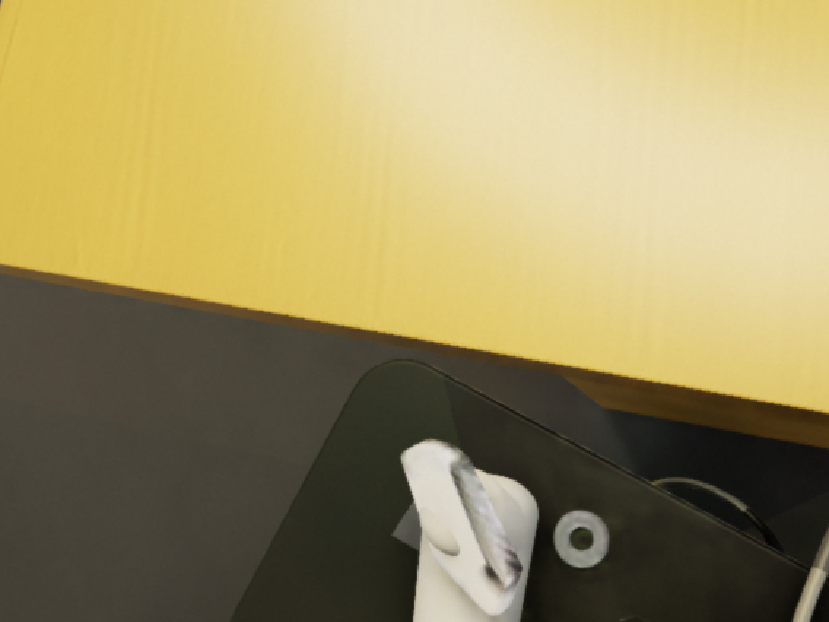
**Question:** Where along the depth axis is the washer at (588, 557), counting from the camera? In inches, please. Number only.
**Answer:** 15.2

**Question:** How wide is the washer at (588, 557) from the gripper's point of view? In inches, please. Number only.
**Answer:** 0.8

